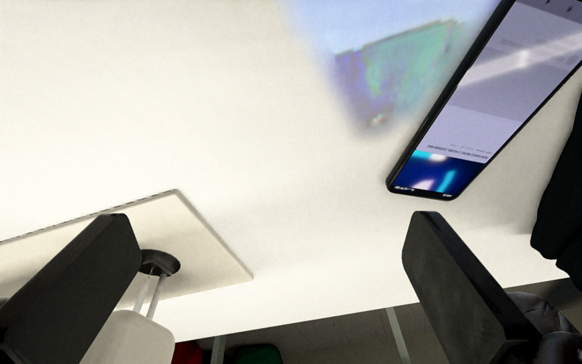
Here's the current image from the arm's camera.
What forward distance along the approach axis separates the fingertips from the black smartphone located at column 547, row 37 (cm)? Round it. Just the number.
=> 11
In 3D, how far are the fingertips from point column 94, row 215 (cm)? Round it. Just the number.
=> 25
would 7 cm of forward travel leave the gripper short of point column 424, row 174
Answer yes or no.
=> yes
Which direction and how far sideways to align the fingertips with the black smartphone (cm)? Round it.
=> right by 16
